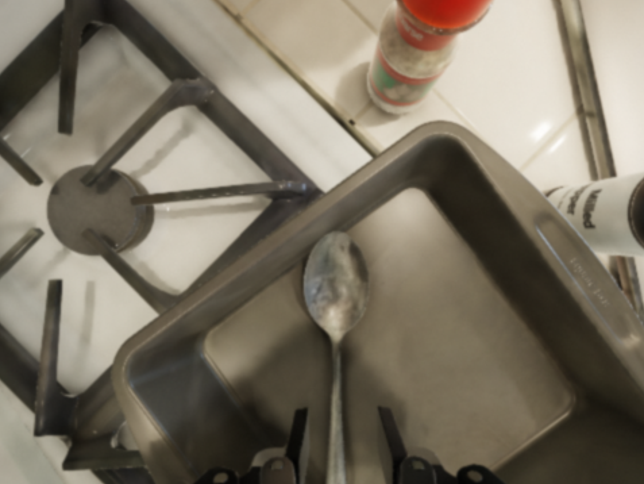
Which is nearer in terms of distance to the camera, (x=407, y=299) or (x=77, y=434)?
(x=407, y=299)

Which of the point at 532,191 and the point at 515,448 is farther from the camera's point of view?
the point at 515,448

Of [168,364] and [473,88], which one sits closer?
[168,364]

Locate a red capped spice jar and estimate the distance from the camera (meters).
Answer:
(405, 38), 0.143 meters

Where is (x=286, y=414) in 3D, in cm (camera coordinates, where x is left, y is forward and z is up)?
(2.2, 19.8, -11.0)

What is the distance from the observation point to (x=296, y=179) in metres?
0.218

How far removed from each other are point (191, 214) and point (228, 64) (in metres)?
0.123

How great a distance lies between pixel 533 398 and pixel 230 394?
194 millimetres

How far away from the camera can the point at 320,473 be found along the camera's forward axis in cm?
19.8

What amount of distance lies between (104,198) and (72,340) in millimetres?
128

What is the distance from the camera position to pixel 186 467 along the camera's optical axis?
15.6 cm

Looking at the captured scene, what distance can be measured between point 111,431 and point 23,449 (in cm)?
7.1

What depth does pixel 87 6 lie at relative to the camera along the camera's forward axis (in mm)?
212

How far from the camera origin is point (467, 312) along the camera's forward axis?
0.624 feet

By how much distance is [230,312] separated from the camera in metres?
0.197

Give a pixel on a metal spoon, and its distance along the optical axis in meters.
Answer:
(334, 280), 0.191 meters

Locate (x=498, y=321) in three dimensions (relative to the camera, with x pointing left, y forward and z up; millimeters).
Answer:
(-113, 189, -50)

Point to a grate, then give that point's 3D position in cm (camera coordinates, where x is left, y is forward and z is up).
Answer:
(49, 57), at (20.3, 22.9, 13.8)

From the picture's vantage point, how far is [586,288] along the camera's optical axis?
14.3 cm

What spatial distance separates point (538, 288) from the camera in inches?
6.30
